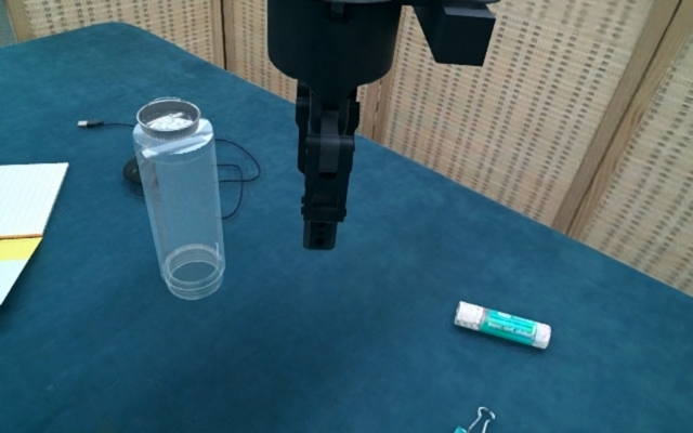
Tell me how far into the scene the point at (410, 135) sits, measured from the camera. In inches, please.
46.0

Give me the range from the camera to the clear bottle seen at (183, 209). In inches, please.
17.9

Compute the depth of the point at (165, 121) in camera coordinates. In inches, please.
17.5

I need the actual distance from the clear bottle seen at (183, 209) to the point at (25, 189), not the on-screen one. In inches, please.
12.6

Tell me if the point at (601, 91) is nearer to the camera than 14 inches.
no

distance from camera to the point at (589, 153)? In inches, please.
36.4

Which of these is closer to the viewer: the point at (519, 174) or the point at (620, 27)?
point at (620, 27)

